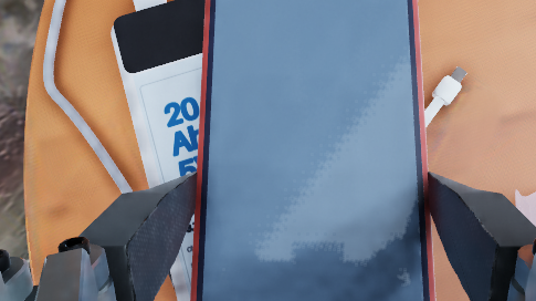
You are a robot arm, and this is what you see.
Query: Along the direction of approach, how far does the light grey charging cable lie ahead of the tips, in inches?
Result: approximately 4.0 inches
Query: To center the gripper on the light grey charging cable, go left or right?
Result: left
